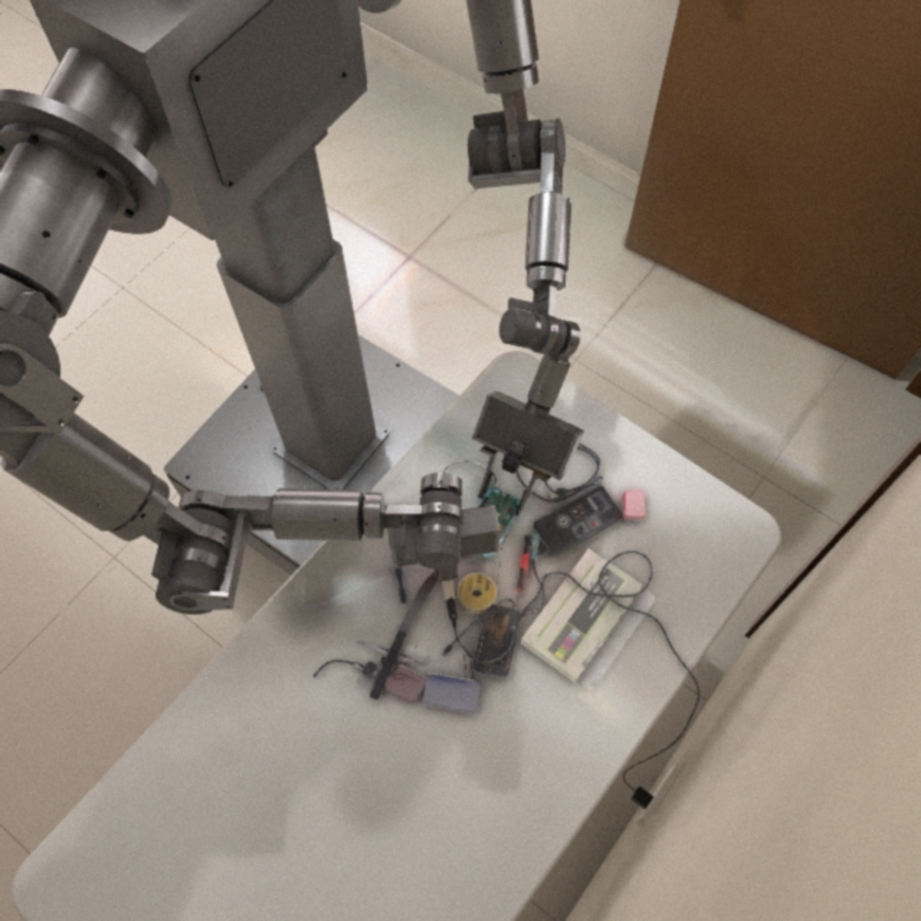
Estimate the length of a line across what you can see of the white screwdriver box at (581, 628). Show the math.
Real size ≈ 14.4 cm
Edge pixels: (555, 667), (604, 595)
Size in the image = √((604 - 555)² + (667 - 595)²) = 87 px
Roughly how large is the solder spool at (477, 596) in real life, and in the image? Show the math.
Real size ≈ 6.8 cm
Edge pixels: (477, 572), (477, 614)
Size in the image = 614 - 572 = 42 px
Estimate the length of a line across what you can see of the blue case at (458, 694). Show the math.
Real size ≈ 8.4 cm
Edge pixels: (426, 688), (479, 698)
Size in the image = √((479 - 426)² + (698 - 688)²) = 54 px
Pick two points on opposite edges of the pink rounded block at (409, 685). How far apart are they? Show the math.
Real size ≈ 5.7 cm
Edge pixels: (390, 675), (421, 692)
Size in the image = √((421 - 390)² + (692 - 675)²) = 35 px
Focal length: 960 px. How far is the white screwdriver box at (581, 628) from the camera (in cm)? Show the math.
Distance = focal length × real size / size in the image = 960 × 14.4 / 87 = 158.9 cm
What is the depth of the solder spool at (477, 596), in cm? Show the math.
Distance = focal length × real size / size in the image = 960 × 6.8 / 42 = 155.4 cm
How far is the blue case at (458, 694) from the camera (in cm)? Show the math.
Distance = focal length × real size / size in the image = 960 × 8.4 / 54 = 149.3 cm
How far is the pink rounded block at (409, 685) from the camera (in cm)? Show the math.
Distance = focal length × real size / size in the image = 960 × 5.7 / 35 = 156.3 cm
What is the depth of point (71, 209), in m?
0.985
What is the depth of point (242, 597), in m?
2.361
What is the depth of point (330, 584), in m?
1.596
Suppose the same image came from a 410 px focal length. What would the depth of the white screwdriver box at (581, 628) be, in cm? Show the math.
Distance = focal length × real size / size in the image = 410 × 14.4 / 87 = 67.9 cm
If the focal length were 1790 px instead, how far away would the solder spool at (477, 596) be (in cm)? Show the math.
Distance = focal length × real size / size in the image = 1790 × 6.8 / 42 = 289.8 cm
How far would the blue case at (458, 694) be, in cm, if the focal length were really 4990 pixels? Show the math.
Distance = focal length × real size / size in the image = 4990 × 8.4 / 54 = 776.2 cm
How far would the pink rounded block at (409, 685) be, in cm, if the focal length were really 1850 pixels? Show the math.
Distance = focal length × real size / size in the image = 1850 × 5.7 / 35 = 301.3 cm
